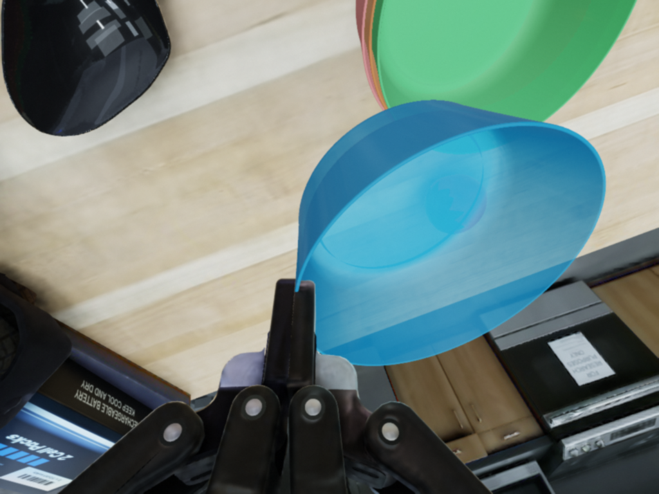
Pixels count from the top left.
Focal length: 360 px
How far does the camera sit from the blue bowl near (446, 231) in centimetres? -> 18.4 cm.
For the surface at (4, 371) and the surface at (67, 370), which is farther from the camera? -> The surface at (67, 370).
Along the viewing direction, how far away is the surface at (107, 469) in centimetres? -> 7.8 cm.
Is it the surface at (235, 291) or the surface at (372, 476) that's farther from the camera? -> The surface at (235, 291).
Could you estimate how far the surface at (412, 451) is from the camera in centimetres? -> 8.1 cm.
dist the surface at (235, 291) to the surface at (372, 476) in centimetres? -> 24.8 cm.
